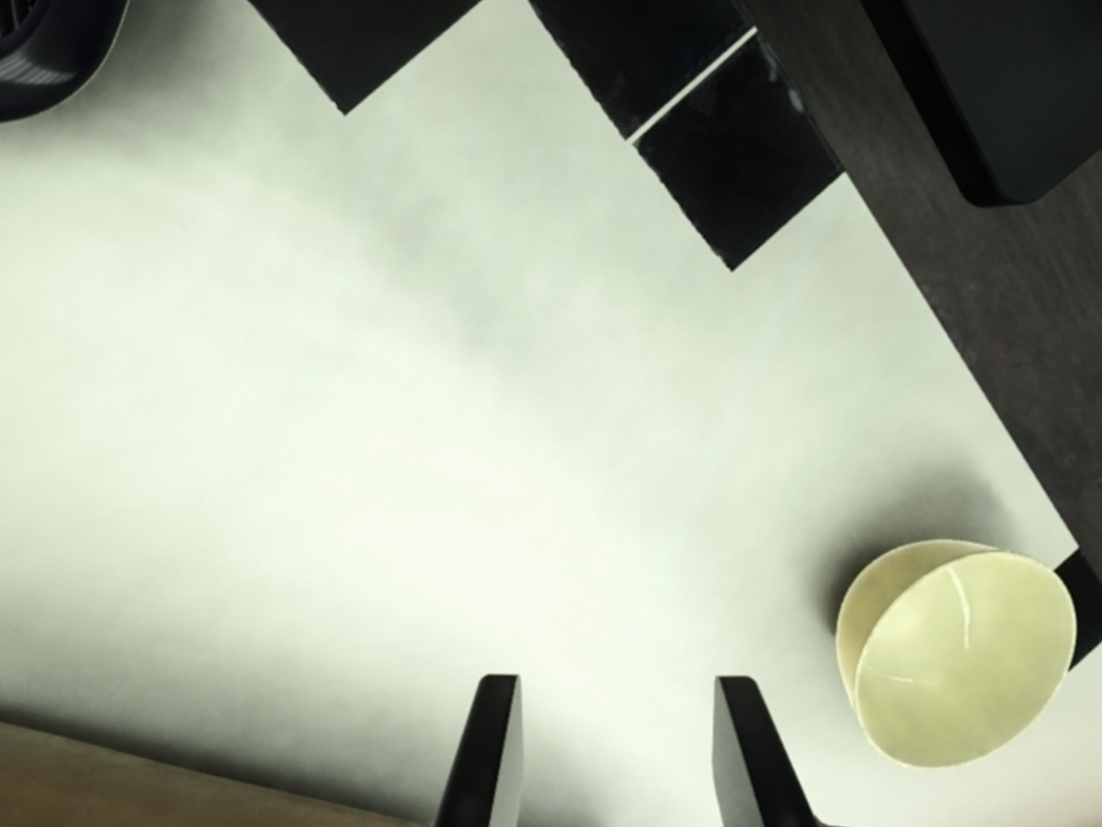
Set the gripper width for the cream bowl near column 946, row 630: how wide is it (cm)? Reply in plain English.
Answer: The span of the cream bowl near column 946, row 630 from edge to edge is 8.4 cm.
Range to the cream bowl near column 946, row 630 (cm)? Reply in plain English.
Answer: From the lens, the cream bowl near column 946, row 630 is about 21.9 cm away.
